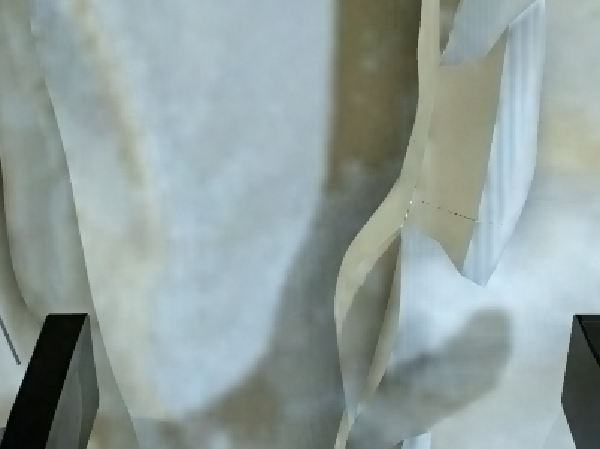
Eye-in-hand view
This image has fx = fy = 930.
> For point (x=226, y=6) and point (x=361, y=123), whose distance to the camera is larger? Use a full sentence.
Ranking point (x=226, y=6) and point (x=361, y=123) by depth, the farther comes out as point (x=361, y=123).
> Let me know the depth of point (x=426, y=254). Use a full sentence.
The range from the camera to point (x=426, y=254) is 184 mm.
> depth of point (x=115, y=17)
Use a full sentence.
Relative to the camera, point (x=115, y=17) sits at a depth of 153 mm.
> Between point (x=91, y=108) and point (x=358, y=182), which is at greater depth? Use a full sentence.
Of the pair point (x=91, y=108) and point (x=358, y=182), the one farther out is point (x=358, y=182).
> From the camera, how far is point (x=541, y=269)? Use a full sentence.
The distance from the camera to point (x=541, y=269) is 191 mm.
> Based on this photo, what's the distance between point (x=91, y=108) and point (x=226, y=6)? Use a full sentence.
As the crow flies, point (x=91, y=108) to point (x=226, y=6) is 31 mm.
